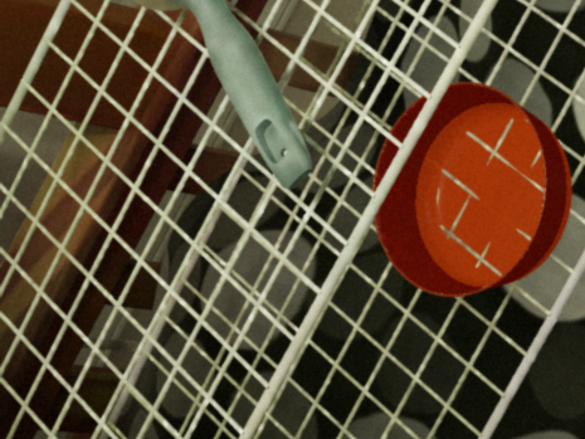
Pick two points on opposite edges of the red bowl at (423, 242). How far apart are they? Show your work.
Physical size ≈ 11.7 cm
Edge pixels: (430, 292), (532, 114)
Apparent size = √((532 - 430)² + (292 - 114)²) = 205 px
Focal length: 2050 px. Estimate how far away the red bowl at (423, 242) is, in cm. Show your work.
Depth = focal length · physical size / apparent size = 2050 · 11.7 / 205 = 117.0 cm
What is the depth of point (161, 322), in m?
1.29
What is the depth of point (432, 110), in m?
0.94
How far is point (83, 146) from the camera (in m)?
1.41
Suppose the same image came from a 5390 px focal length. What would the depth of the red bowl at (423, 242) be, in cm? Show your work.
Depth = focal length · physical size / apparent size = 5390 · 11.7 / 205 = 307.6 cm
